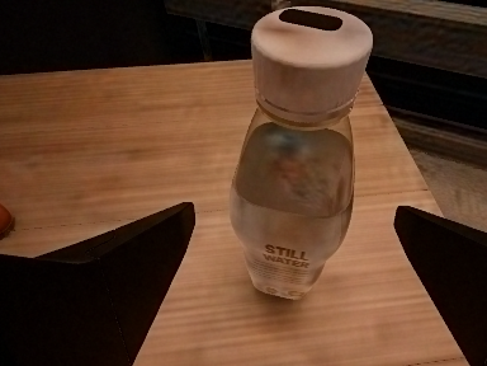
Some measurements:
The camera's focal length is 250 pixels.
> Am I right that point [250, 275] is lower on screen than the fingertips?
Yes.
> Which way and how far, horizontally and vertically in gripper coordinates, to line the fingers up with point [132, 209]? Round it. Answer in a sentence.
In the gripper's own frame, pointing the fingers straight at point [132, 209] calls for a shift of 17 cm to the left and 7 cm down.
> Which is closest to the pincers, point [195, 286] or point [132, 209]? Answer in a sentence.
Point [195, 286] is nearest.
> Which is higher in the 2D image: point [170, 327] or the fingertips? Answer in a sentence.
In the 2D image, the fingertips appear higher than point [170, 327].
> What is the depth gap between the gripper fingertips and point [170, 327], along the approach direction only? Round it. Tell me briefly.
Roughly 5 cm ahead of the tips.
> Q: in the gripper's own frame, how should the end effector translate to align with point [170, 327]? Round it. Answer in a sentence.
It needs 10 cm to the left and 14 cm down.
